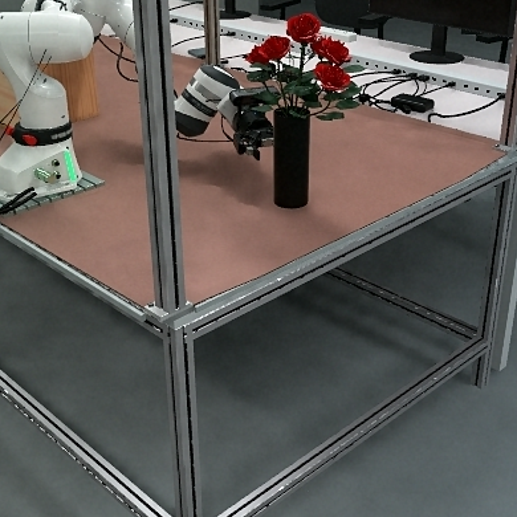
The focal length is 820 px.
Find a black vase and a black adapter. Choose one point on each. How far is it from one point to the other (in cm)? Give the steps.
Black vase: pixel (297, 192), depth ≈ 180.4 cm
Black adapter: pixel (404, 101), depth ≈ 244.2 cm
Gap across the image ≈ 47.5 cm
Depth gap = 244.2 − 180.4 = 63.8 cm
Straight-line distance = √(gap across the image² + depth gap²) = √(47.5² + 63.8²) = 79.5 cm
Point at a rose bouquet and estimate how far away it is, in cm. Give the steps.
Pixel: (341, 81)
Edges: (245, 58), (359, 72)
Size in pixels = √((359 − 245)² + (72 − 58)²) = 115 px
Real size ≈ 24.3 cm
Depth = focal length × real size / size in pixels = 820 × 24.3 / 115 = 173.3 cm
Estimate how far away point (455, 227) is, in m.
3.45
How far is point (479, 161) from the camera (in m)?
2.06
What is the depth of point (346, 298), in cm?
294.0
